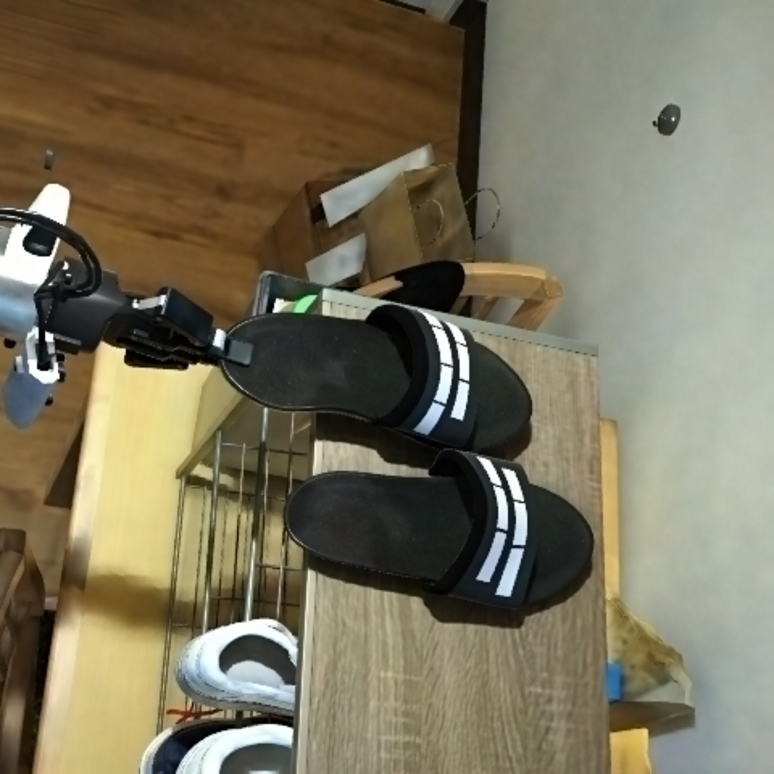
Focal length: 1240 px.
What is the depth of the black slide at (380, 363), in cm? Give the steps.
Physical size: about 10.5 cm
Edge pixels: (367, 420), (394, 305)
Size in pixels = sqrt((394 - 367)^2 + (420 - 305)^2) = 118 px
Distance from the camera = focal length * physical size / size in pixels = 1240 * 10.5 / 118 = 110.3 cm
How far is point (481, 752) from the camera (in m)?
1.076
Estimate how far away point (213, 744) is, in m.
1.122
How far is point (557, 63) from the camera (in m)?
2.599
